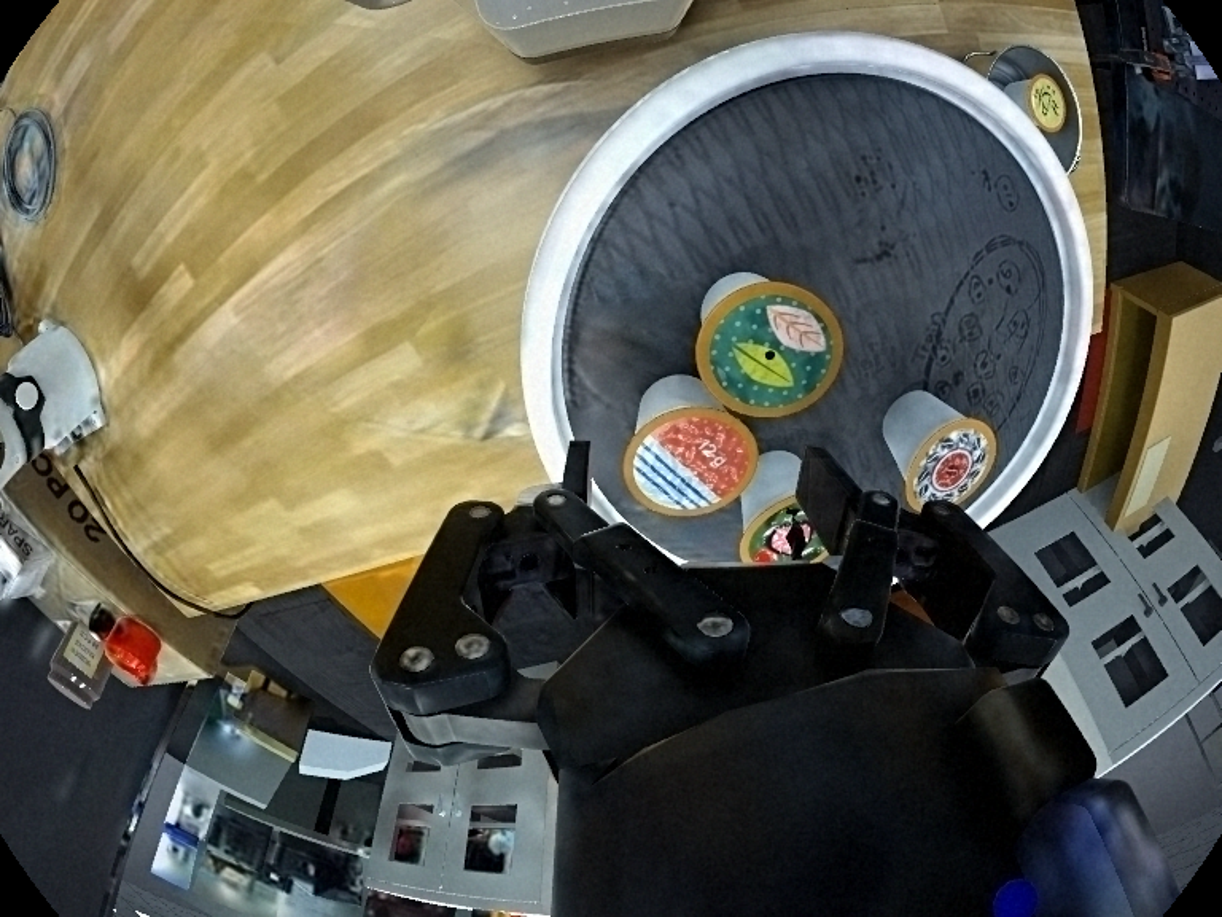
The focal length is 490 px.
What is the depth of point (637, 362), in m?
0.20
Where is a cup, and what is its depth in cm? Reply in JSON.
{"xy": [678, 416], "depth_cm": 17.0}
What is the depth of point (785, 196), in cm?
16.3
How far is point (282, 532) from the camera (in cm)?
53.9
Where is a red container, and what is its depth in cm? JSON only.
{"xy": [131, 648], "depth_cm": 55.8}
